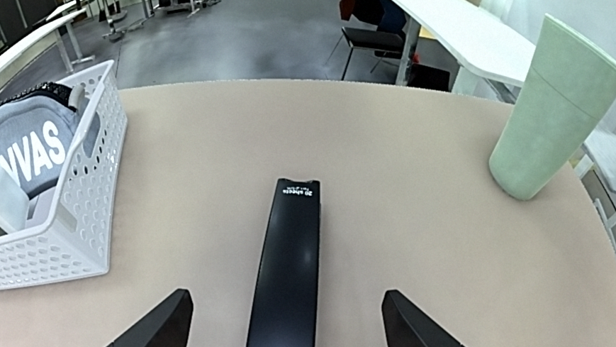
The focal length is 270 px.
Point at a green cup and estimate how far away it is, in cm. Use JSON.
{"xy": [578, 94], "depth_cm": 10.4}
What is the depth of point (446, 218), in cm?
18.7
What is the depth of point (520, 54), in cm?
53.6
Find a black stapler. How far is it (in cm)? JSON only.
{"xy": [281, 327], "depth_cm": 9.4}
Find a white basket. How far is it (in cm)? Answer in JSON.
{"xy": [52, 240], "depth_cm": 10.9}
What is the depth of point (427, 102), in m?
0.293
